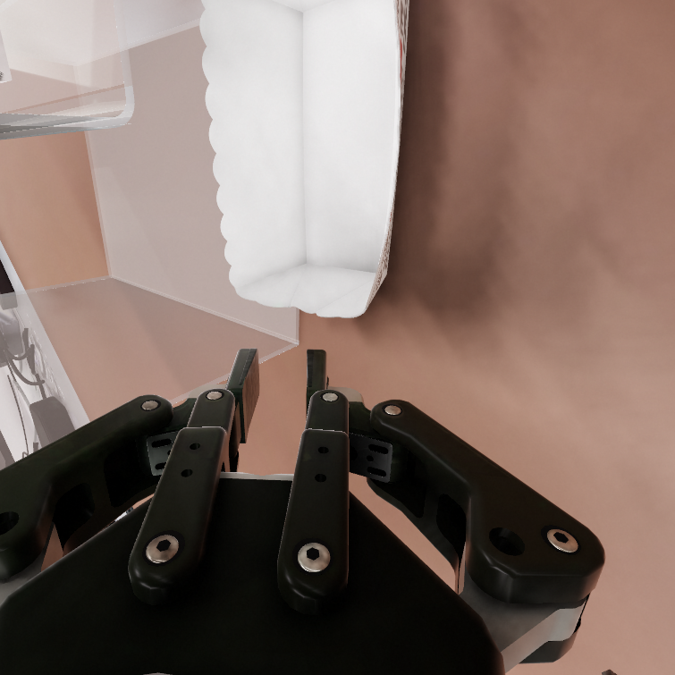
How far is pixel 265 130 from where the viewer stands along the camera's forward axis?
0.17 meters

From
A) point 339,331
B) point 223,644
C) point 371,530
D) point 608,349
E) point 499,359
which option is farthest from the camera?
point 339,331

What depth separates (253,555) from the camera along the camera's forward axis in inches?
2.85

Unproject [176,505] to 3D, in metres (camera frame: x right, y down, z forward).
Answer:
(-0.032, 0.032, 0.073)

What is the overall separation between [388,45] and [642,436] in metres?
0.17

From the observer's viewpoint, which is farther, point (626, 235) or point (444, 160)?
point (444, 160)

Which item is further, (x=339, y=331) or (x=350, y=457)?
(x=339, y=331)

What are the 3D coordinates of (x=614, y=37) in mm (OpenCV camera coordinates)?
(77, -86, 118)

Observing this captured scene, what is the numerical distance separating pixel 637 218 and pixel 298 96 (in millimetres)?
136

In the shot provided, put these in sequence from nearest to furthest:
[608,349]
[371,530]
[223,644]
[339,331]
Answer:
[223,644] < [371,530] < [608,349] < [339,331]

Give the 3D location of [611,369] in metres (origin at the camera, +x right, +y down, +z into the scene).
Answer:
(0.092, 0.010, 0.146)

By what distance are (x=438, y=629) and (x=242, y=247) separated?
0.510ft

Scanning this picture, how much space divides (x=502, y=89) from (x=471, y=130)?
0.047 ft

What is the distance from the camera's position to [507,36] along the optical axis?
5.14 inches

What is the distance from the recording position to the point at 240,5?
144 mm

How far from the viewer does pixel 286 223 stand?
185 millimetres

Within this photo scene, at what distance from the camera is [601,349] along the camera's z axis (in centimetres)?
14.5

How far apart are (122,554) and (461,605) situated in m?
0.06

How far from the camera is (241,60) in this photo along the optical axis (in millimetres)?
153

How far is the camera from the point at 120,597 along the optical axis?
6.2 cm

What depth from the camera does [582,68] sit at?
124 mm

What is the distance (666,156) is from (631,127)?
13 mm

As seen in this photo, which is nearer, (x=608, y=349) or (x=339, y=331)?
(x=608, y=349)
